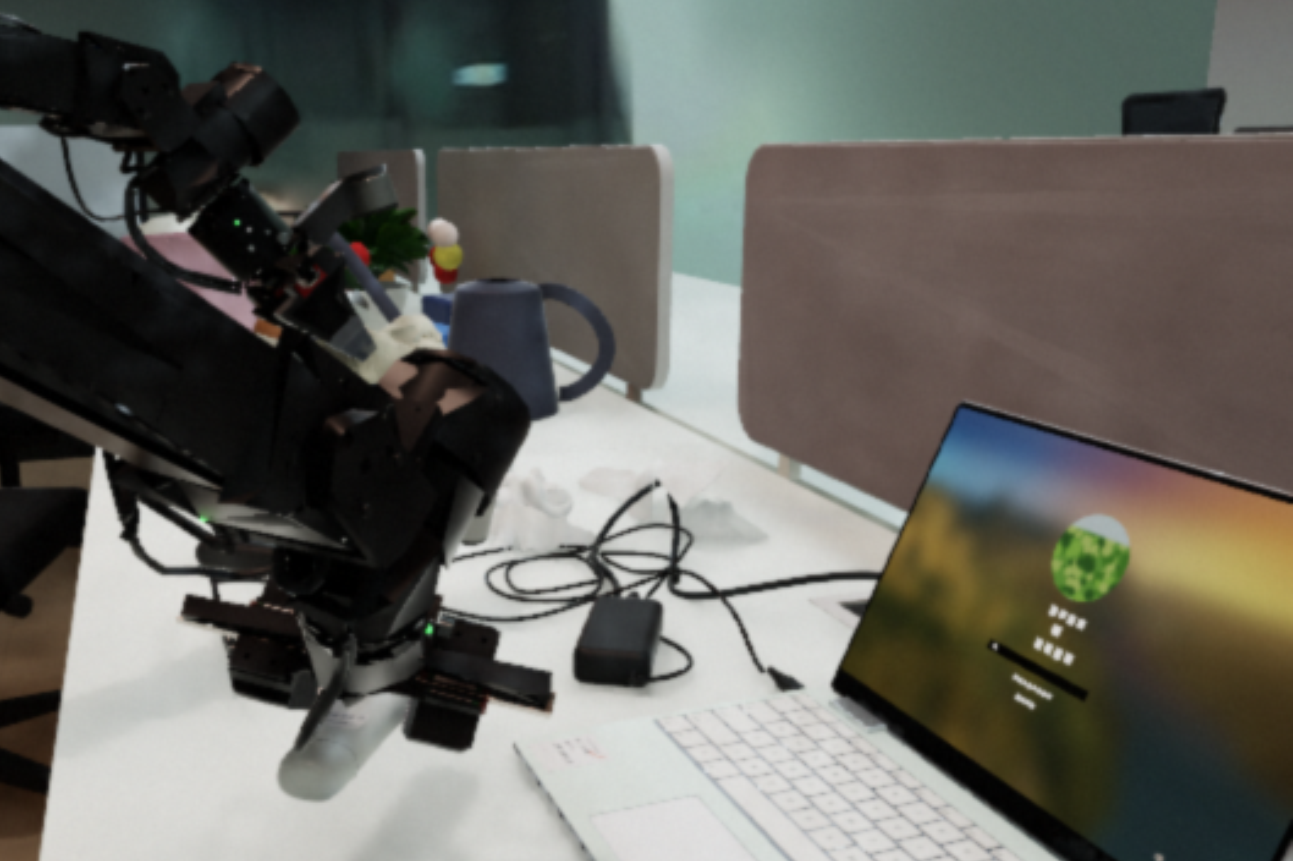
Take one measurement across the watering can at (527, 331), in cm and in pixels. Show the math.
True size: about 22.0 cm
Edge pixels: (469, 281), (593, 387)
Apparent size = sqrt((593 - 469)^2 + (387 - 281)^2) = 163 px
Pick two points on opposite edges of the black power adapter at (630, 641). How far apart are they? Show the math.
True size: about 5.2 cm
Edge pixels: (581, 630), (657, 648)
Apparent size = sqrt((657 - 581)^2 + (648 - 630)^2) = 78 px
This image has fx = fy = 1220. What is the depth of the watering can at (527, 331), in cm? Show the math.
Distance = focal length * true size / apparent size = 1220 * 22.0 / 163 = 164.7 cm
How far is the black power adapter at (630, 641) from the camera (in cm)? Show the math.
Distance = focal length * true size / apparent size = 1220 * 5.2 / 78 = 81.3 cm
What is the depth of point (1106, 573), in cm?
62.0
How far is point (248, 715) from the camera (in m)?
0.766
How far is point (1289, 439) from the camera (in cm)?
72.3
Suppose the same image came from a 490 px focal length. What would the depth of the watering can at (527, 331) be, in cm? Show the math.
Distance = focal length * true size / apparent size = 490 * 22.0 / 163 = 66.1 cm
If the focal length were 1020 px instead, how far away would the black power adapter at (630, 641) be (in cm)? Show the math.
Distance = focal length * true size / apparent size = 1020 * 5.2 / 78 = 68.0 cm
